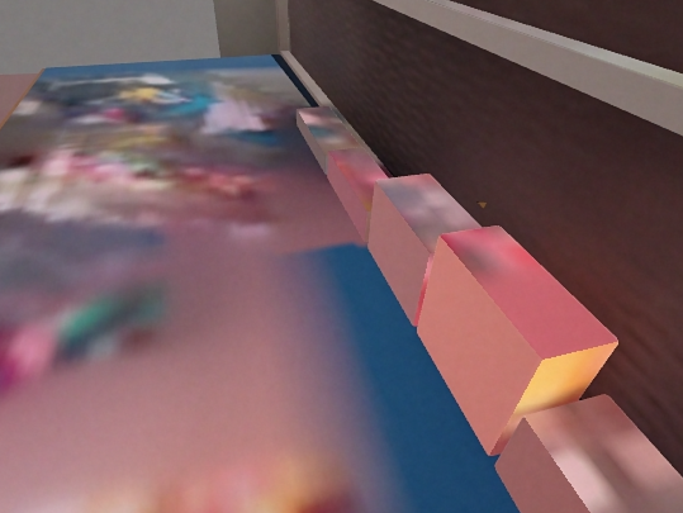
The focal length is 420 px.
Q1. Work out how far the box seen at 501,378 is from the camera's viewpoint.
A1. It's about 302 millimetres away.

Q2. depth of pixel 621,3
A2. I'd estimate 296 millimetres.

Q3. Tell me which of pixel 681,190 and pixel 407,108 is more distant from the lens.
A3. Pixel 407,108 is farther.

Q4. Depth of pixel 634,279 from the viewer?
A4. 322 millimetres from the camera.

Q5. Depth reading at pixel 521,365?
A5. I'd estimate 278 millimetres.

